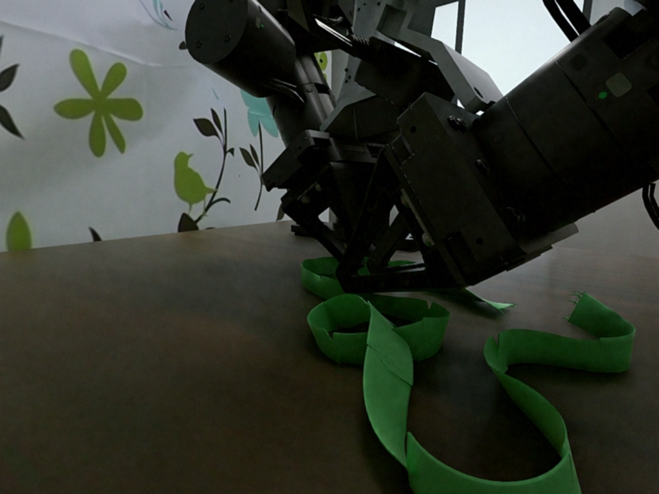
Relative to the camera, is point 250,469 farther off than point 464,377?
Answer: no
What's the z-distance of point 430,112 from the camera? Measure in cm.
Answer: Estimated at 12.3 cm.
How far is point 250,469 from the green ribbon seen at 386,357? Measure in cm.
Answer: ~5.6 cm
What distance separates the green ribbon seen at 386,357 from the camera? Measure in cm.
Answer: It's 13.0 cm away.
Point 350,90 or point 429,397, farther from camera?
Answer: It would be point 350,90.
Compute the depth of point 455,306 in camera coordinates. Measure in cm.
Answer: Maybe 24.0 cm.
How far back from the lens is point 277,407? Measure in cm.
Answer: I'd say 13.0 cm.
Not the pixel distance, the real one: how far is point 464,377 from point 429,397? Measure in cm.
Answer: I'd say 2.4 cm.
